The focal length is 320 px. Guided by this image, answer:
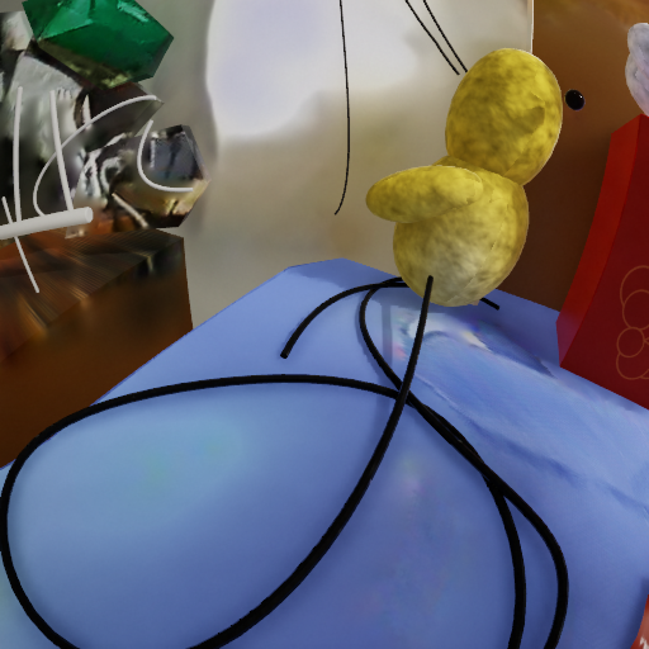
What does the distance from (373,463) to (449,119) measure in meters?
0.218

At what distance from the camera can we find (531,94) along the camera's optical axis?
0.429ft

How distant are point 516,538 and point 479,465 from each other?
3.5 centimetres

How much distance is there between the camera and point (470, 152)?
0.174m

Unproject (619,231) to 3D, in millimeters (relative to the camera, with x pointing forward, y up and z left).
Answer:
(131, 58, -182)

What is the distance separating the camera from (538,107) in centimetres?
13.4

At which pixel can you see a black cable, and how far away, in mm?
[555,550], 74 mm

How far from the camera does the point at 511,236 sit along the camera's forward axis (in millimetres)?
182

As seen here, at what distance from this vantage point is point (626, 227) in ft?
0.416

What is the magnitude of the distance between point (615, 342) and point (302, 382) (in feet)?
0.692

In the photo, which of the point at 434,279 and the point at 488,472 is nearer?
the point at 488,472

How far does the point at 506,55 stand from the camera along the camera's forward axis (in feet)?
0.432

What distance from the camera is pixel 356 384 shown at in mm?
155

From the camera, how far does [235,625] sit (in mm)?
59

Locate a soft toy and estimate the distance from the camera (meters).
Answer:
(514, 94), 0.135 meters

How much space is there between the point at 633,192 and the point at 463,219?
0.120 meters

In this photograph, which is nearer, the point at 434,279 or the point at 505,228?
the point at 505,228

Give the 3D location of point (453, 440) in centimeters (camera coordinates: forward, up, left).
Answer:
(12.4, -5.0, -5.6)
